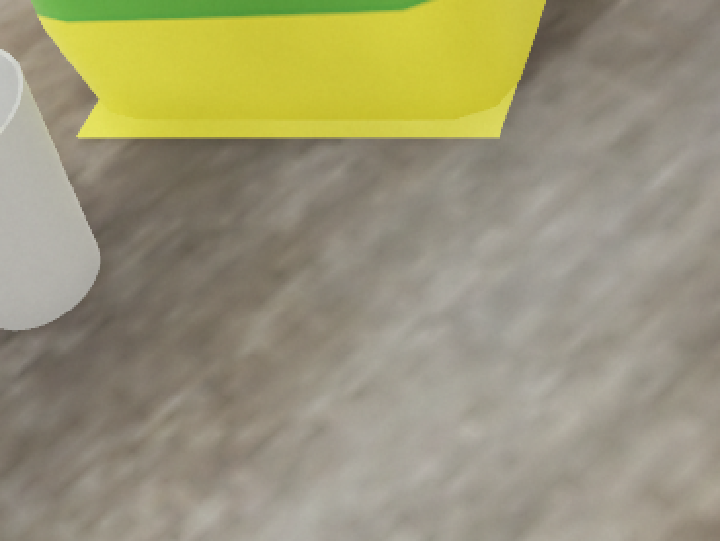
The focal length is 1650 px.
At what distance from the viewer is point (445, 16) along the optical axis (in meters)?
0.312

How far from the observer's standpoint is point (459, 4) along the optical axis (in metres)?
0.312

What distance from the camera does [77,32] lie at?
0.340 m

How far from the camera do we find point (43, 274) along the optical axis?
32.2 centimetres

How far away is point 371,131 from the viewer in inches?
13.41

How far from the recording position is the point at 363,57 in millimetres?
324

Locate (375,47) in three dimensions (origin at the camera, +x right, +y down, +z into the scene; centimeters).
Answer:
(0.3, -4.3, 32.0)

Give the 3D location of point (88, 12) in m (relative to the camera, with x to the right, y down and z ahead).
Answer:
(-0.055, -0.052, 0.335)

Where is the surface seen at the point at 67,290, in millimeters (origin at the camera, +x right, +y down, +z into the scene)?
(-59, 4, 328)

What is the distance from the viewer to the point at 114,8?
332mm

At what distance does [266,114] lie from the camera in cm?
35.1

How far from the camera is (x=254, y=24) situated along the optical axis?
324mm
